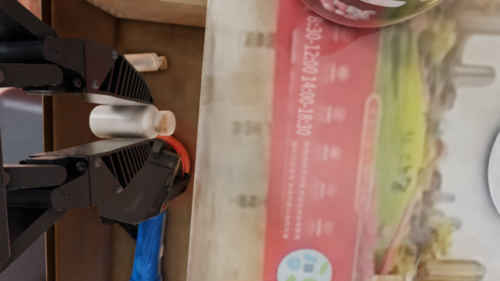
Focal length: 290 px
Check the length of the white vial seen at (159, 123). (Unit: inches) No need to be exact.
It measures roughly 2 in.

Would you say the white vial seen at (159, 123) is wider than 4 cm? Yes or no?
no

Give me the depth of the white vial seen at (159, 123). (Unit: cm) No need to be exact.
The camera is 17 cm from the white vial seen at (159, 123).

